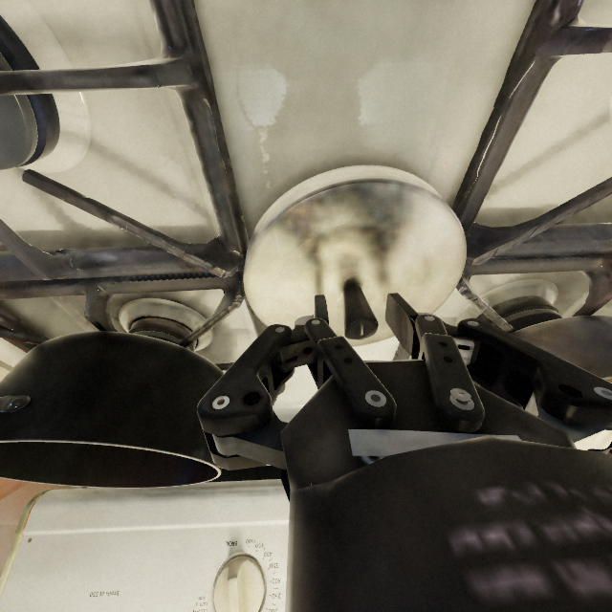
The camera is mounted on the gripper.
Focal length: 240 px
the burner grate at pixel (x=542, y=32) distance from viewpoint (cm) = 9.9
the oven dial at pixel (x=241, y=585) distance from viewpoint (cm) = 23.7
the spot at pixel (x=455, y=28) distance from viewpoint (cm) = 10.3
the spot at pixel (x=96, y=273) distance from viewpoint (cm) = 18.2
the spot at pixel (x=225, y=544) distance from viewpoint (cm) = 26.1
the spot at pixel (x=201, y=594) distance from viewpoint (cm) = 24.5
